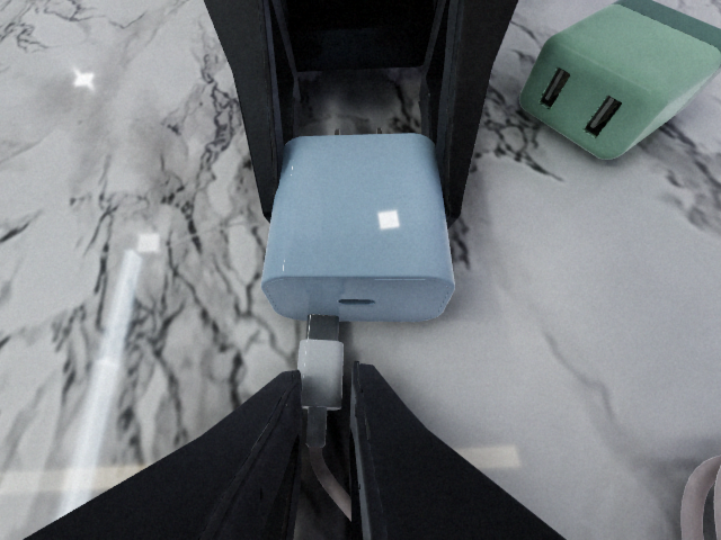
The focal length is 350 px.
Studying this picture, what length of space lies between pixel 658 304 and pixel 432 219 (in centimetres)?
7.2

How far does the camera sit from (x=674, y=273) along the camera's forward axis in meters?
0.11

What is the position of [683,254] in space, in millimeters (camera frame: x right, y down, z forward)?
(94, -4, 110)

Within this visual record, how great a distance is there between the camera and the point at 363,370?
72 millimetres

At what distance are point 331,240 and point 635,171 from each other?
0.374 feet

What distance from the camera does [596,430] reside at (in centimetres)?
8.6

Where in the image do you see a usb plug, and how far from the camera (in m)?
(317, 351), 0.083 m

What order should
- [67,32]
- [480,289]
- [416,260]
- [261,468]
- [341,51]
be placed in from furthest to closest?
1. [67,32]
2. [341,51]
3. [480,289]
4. [416,260]
5. [261,468]

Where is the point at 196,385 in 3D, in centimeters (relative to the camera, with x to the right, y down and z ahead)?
(-4.2, 2.9, 8.6)

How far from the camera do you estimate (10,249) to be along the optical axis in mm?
102

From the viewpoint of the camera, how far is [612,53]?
0.11 meters

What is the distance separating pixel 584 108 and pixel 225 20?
0.364ft

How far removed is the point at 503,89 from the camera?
14.5 centimetres

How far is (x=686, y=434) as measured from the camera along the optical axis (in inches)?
3.40

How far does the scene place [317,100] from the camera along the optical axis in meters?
0.14

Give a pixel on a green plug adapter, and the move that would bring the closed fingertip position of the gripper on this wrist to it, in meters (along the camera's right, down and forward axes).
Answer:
(572, 91), offset (0.078, -0.087, 0.040)

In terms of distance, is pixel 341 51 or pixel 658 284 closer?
pixel 658 284

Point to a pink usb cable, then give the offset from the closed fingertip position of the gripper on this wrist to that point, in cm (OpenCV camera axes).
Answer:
[331, 487], offset (0.4, 1.6, -0.9)

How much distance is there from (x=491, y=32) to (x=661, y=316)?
0.281 feet

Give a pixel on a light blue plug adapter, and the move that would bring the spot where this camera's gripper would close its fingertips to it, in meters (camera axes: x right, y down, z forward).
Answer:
[334, 253], offset (0.004, -0.032, -0.006)
